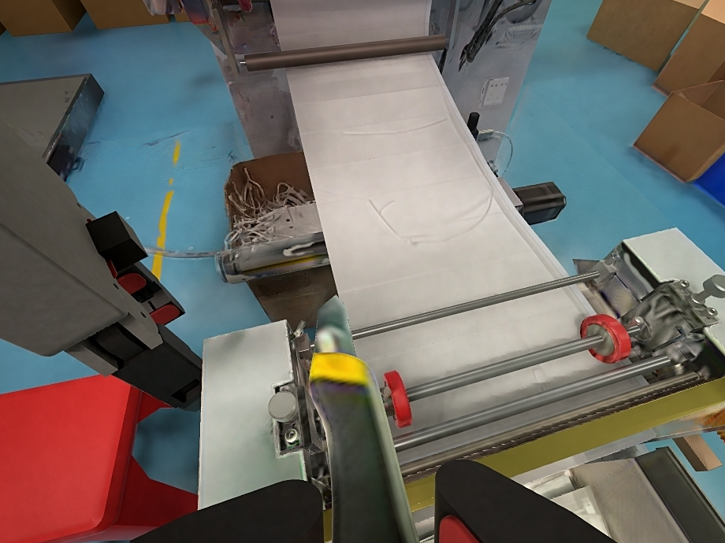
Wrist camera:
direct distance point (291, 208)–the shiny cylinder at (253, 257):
44.2 cm
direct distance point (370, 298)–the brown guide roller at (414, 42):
53.1 cm
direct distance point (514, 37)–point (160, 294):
122.4 cm
